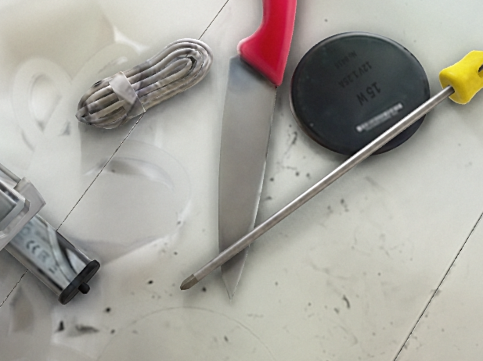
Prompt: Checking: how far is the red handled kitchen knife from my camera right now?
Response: 57.9 centimetres

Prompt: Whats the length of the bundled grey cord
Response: 9.5 centimetres

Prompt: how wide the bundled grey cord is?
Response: 2.8 centimetres

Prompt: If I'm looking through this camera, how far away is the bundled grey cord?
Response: 56.6 centimetres

